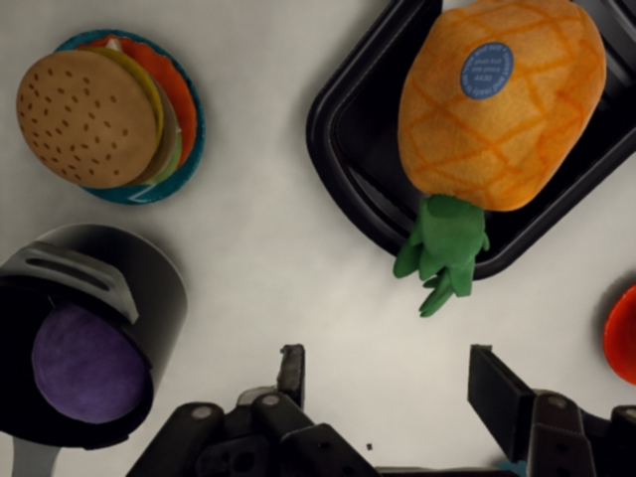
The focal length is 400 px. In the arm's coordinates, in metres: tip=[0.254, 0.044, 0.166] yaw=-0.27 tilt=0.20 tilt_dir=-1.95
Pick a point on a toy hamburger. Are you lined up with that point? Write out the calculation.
Toy hamburger: at (135, 116)
Where the gripper would land: (361, 259)
Error right in the picture ≈ -0.114 m
Error up in the picture ≈ 0.095 m
Picture right, in the arm's axes = (cos(yaw), sin(yaw)) = (cos(-0.27), sin(-0.27)) = (0.964, -0.267)
Picture up, in the arm's axes = (-sin(yaw), cos(yaw)) = (0.267, 0.964)
Move = error right × picture right + error up × picture up = -0.114 × (0.964, -0.267) + 0.095 × (0.267, 0.964) = (-0.085, 0.122) m
Goal = tip + move = (0.254, 0.044) + (-0.085, 0.122) = (0.169, 0.166) m
Distance to move = √((-0.085)² + 0.122²) = 0.149 m
Lined up (within 0.02 m)? 0.149 ≥ 0.02, so no
